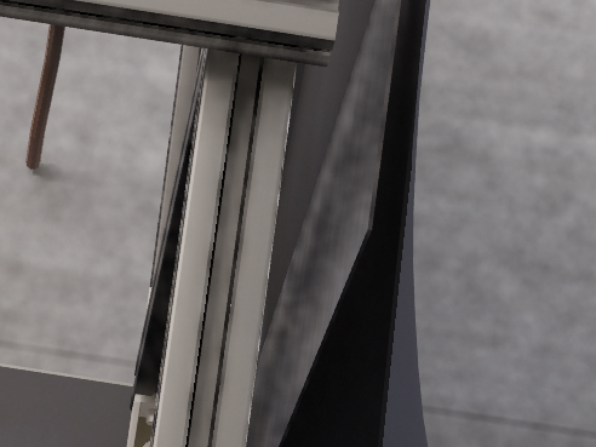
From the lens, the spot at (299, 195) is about 1.51 m away.
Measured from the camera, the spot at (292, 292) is 1.39 m away.
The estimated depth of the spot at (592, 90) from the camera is 2.48 m.
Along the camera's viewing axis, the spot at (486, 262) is 2.45 m out.
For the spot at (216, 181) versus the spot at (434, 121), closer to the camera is the spot at (216, 181).
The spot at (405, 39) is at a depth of 1.15 m.
